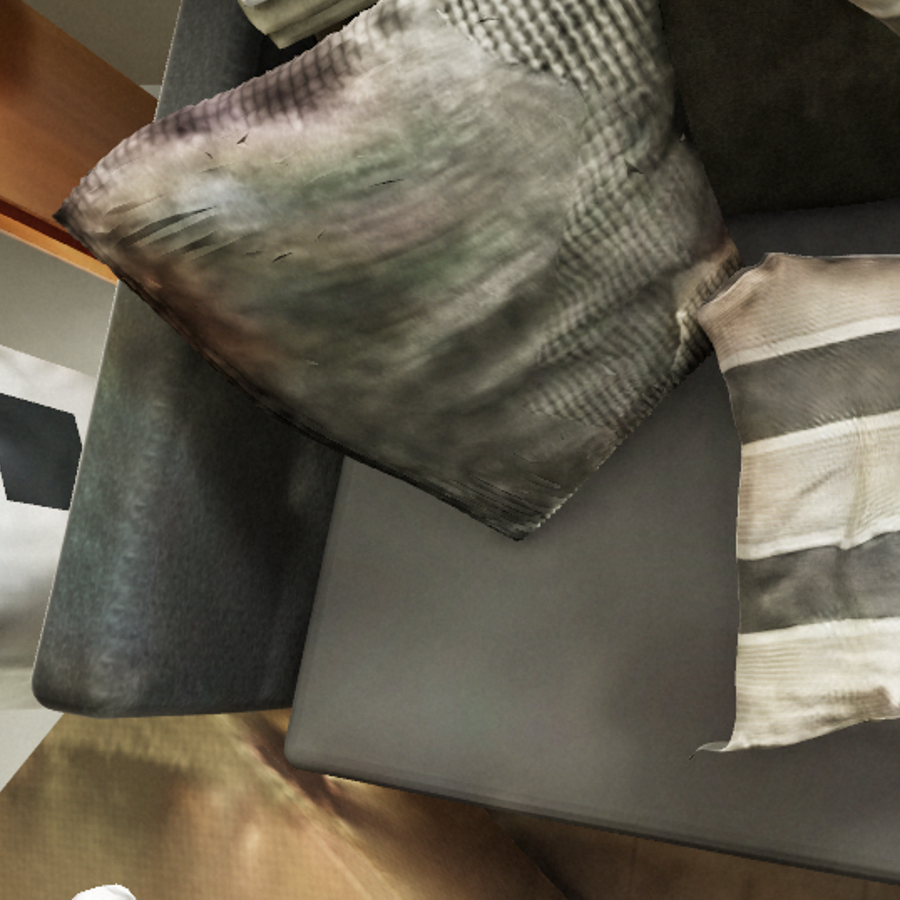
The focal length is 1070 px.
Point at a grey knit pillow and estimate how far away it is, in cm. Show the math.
Location: (419, 233)
Edges: (258, 406), (658, 0)
Size in the image = sqrt((658 - 258)^2 + (406 - 0)^2) = 570 px
True size ≈ 48.1 cm
Depth = focal length * true size / size in the image = 1070 * 48.1 / 570 = 90.3 cm
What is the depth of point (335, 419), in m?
0.94
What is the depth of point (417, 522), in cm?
116.1
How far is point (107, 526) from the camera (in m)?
0.99
